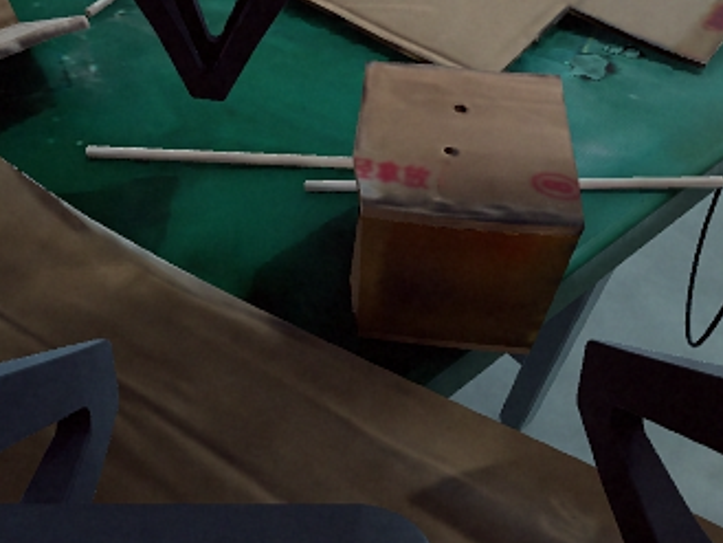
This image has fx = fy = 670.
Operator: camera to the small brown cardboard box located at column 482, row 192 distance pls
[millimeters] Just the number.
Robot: 206
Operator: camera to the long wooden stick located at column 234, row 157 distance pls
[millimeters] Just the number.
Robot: 313
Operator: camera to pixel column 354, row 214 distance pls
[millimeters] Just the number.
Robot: 299
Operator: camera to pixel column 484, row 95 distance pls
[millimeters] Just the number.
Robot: 239
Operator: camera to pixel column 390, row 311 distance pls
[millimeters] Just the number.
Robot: 240
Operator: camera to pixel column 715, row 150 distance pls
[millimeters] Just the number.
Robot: 343
